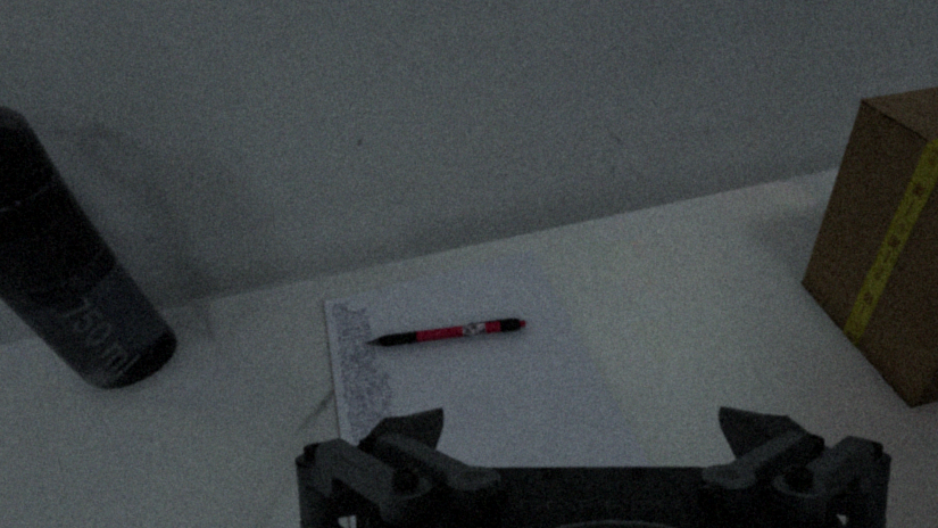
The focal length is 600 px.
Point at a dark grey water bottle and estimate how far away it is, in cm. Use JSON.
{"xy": [33, 272], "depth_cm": 43.0}
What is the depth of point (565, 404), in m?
0.477
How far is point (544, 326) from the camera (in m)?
0.541
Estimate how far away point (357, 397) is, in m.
0.489
